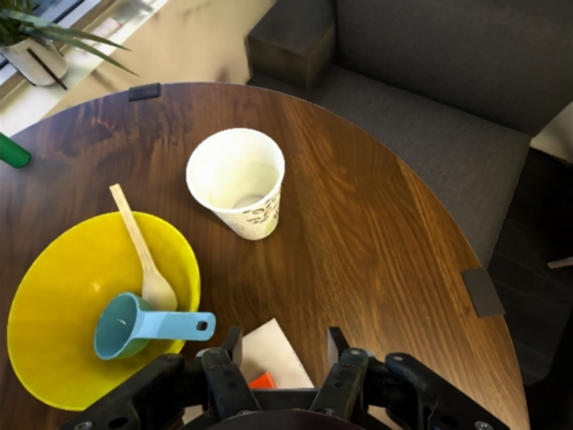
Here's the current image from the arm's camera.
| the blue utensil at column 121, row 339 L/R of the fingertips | left |
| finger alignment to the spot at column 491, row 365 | right by 20 cm, then down by 7 cm |
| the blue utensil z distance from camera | 31 cm |
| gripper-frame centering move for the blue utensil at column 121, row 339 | left by 17 cm, then down by 5 cm |
